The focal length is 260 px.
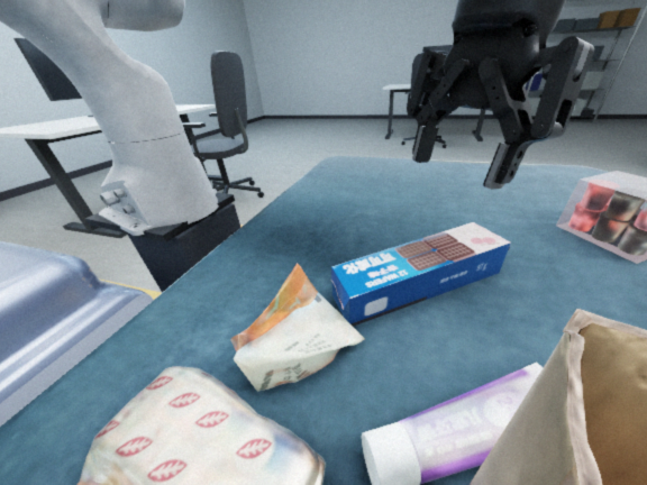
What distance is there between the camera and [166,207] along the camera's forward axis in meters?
0.46

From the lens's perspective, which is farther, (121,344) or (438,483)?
(121,344)

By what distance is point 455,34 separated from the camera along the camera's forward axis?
0.22 meters

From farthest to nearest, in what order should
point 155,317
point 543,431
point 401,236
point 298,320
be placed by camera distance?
point 401,236 → point 155,317 → point 298,320 → point 543,431

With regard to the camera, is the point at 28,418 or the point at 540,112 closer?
the point at 540,112

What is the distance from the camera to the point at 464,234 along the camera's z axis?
30.8 centimetres

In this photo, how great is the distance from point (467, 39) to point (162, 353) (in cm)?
40.0

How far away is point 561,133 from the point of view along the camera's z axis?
175mm

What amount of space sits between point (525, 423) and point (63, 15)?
0.53 metres

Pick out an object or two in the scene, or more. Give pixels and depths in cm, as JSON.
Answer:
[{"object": "blue cookie box", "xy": [437, 273], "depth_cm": 26.5}, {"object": "clear box", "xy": [635, 235], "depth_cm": 29.4}]

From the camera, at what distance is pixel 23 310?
33.3 centimetres

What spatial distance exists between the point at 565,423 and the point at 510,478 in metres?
0.05

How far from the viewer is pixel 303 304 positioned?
10.16 inches

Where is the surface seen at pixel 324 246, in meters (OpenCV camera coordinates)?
(0.005, 0.007, 0.393)

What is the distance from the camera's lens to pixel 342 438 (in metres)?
0.18

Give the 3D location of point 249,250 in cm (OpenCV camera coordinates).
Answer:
(-10.8, 1.4, 40.0)

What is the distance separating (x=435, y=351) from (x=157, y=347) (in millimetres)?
272

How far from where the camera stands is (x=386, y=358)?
0.760ft
